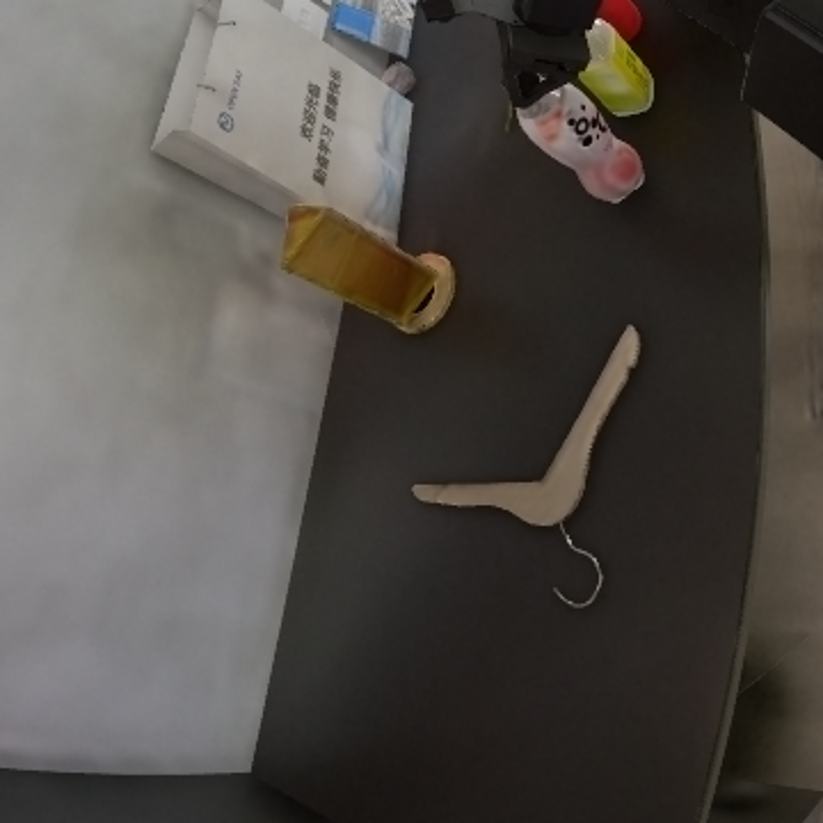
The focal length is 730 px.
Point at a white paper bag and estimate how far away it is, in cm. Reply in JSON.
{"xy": [243, 65], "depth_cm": 86.9}
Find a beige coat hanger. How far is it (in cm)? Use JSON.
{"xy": [574, 462], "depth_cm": 67.2}
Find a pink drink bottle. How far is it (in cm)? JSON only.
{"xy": [584, 124], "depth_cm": 62.7}
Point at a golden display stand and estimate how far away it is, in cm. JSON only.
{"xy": [316, 250], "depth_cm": 80.0}
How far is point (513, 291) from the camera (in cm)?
81.9
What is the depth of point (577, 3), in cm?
48.3
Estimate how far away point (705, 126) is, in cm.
68.0
